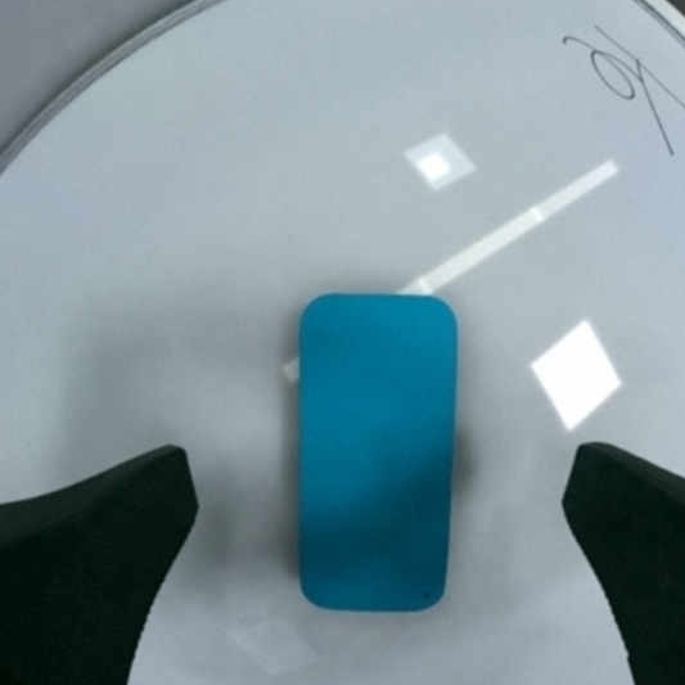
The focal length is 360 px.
In order to align with the surface at <438, 63>, should the arm translate left or right? Tell me briefly. -> Hmm, right.
What is the vertical displacement of the surface at <438, 63> from the gripper axis in the tool frame? Tell me briefly. -> 154mm up in the tool frame.
how far do the fingers have to go forward to get to the blue rounded slab at <388, 462>
Tell me briefly. -> The blue rounded slab at <388, 462>: 20mm.
How much approach distance remains between the fingertips and the surface at <438, 63>? Tell me briefly. -> 92mm.
To center the surface at <388, 351> on the gripper's axis, what sideways and vertical motion is required? Tell me briefly. -> 2mm to the right and 26mm up, then it's aligned.
